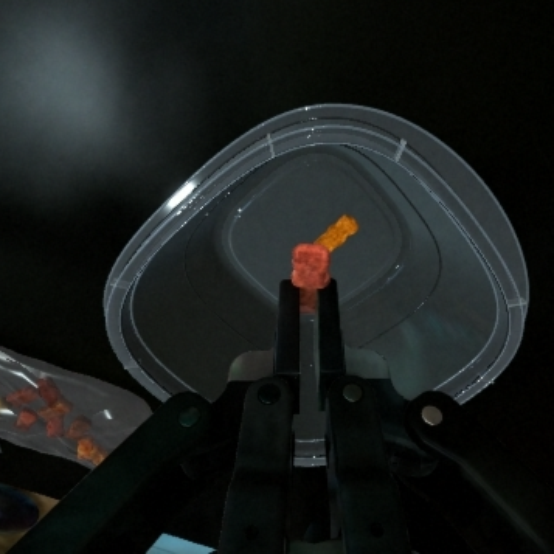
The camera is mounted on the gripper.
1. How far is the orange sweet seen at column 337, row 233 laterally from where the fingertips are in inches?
right: 0.7
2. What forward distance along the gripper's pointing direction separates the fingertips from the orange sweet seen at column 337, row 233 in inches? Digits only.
3.4
